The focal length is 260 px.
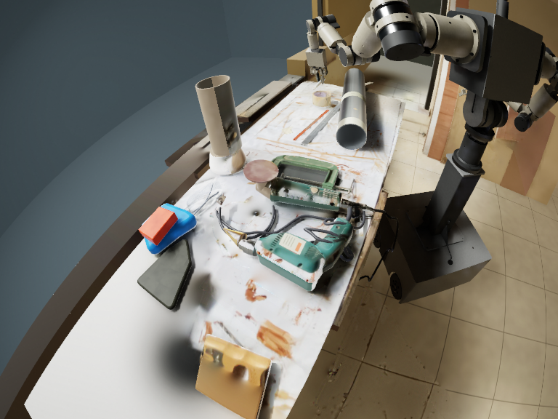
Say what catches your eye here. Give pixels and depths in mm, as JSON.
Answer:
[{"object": "teal power drill", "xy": [296, 253], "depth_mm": 552}, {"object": "black power cables", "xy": [269, 227], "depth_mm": 671}, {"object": "dark flat slab", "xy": [168, 292], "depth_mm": 557}, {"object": "gray pipe", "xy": [352, 100], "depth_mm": 927}]

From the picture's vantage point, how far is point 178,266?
23.77 inches

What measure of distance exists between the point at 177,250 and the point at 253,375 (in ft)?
1.209

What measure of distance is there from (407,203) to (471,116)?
655 mm

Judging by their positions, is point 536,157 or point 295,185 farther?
point 536,157

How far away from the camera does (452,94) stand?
63.85 inches

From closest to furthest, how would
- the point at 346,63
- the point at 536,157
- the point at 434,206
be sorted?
1. the point at 346,63
2. the point at 434,206
3. the point at 536,157

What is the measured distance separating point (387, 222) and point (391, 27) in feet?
3.068

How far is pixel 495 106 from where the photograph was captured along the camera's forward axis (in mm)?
627

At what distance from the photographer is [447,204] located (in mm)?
957

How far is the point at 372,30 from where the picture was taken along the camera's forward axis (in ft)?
1.932

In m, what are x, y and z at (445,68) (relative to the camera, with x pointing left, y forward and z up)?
(-1.315, 1.555, 1.114)

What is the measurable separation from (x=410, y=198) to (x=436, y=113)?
1.053 metres

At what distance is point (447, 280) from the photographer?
104.8cm

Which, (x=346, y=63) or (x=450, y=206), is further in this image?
(x=450, y=206)

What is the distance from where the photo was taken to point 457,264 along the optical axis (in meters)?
1.004

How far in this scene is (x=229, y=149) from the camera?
2.595 ft

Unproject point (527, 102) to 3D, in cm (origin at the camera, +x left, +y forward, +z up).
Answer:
(-87.3, 56.2, 37.4)
